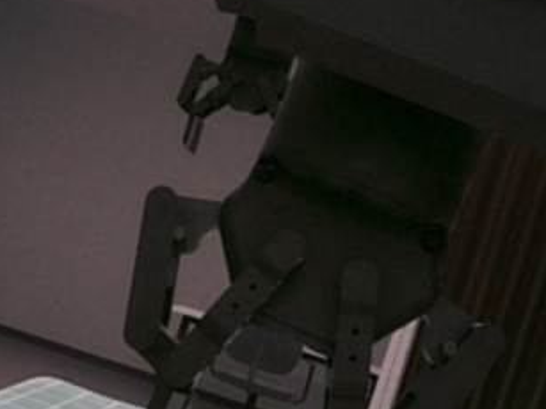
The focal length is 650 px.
the surface at (433,198) / the surface at (347,340) distance:
5.4 cm
estimated 3D distance, the surface at (246,184) to the surface at (456,84):
8.6 cm
nearer of the surface at (347,340) and the surface at (514,64):
the surface at (514,64)
the surface at (324,24) depth value:
17.4 cm
